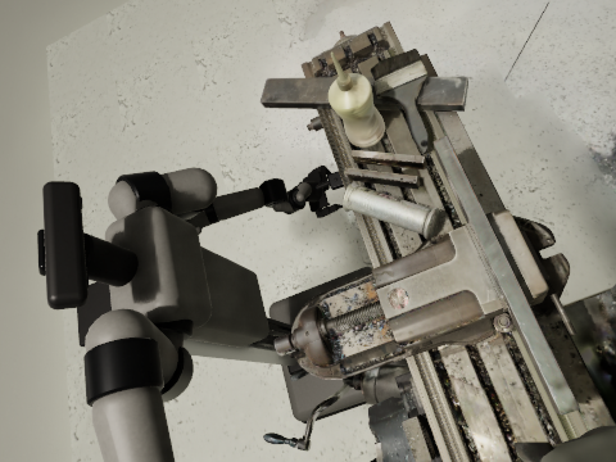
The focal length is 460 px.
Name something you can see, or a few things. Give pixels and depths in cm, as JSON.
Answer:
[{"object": "silver metal cylinder", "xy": [366, 200], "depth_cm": 85.4}, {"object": "white squeeze bottle", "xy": [350, 102], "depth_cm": 82.1}, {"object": "crank handle", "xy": [275, 438], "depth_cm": 110.1}, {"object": "grey metal bar", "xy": [452, 170], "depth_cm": 74.0}]

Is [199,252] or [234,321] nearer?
[199,252]

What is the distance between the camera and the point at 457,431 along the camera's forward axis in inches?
28.67

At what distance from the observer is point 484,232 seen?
0.69m

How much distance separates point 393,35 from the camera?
1.01 m

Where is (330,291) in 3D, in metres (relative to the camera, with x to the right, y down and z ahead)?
(0.043, 0.114, 0.863)

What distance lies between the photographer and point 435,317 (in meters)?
0.72

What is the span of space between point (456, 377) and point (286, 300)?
1163mm

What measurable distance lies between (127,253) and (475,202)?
1.776ft

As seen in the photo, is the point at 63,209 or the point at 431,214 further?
the point at 431,214

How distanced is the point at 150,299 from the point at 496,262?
1.696ft

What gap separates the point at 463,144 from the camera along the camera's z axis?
886 mm

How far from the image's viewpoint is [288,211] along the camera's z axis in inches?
46.83

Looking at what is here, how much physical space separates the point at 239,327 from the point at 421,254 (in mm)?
401

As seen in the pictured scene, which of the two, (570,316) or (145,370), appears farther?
(570,316)

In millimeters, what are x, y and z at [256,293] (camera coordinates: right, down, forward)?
(-116, 142, 1062)

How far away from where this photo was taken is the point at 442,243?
759 millimetres

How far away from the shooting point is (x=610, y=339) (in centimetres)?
75.3
